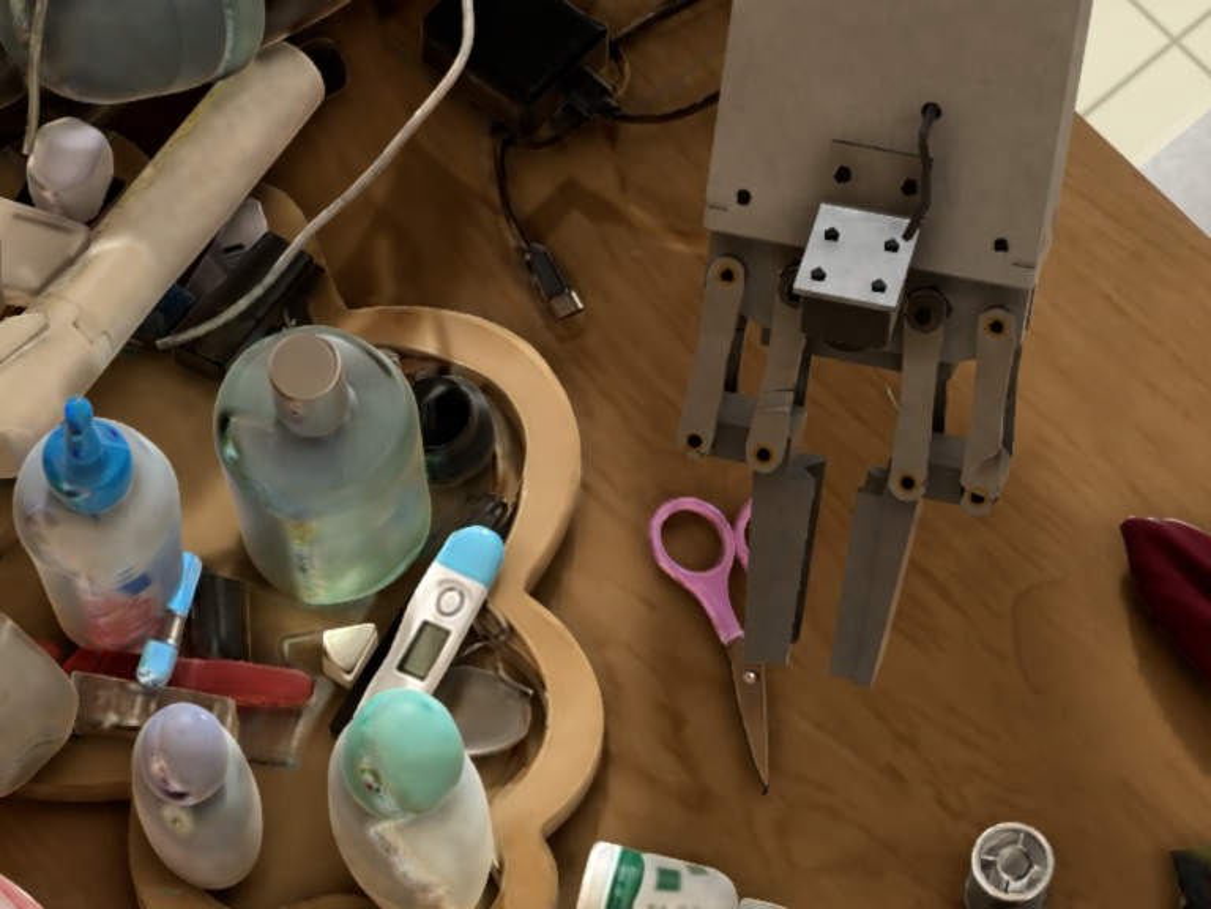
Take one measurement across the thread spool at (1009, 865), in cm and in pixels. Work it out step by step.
Physical size ≈ 2.5 cm
Edges: (971, 865), (1054, 865)
Apparent size = 1054 − 971 = 83 px
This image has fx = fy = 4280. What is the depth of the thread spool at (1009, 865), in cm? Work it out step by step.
Depth = focal length × physical size ÷ apparent size = 4280 × 2.5 ÷ 83 = 128.9 cm
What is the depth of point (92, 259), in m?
1.313
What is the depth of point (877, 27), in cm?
111.1
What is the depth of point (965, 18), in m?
1.105
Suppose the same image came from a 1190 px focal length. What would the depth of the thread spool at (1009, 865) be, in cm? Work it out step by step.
Depth = focal length × physical size ÷ apparent size = 1190 × 2.5 ÷ 83 = 35.8 cm
